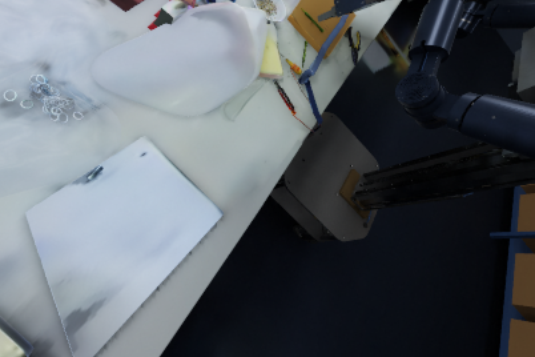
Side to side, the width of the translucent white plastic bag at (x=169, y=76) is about 8.0 inches.
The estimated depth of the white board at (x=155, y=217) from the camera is 20.2 inches.
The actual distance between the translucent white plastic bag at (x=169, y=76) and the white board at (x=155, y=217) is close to 11.4 inches.
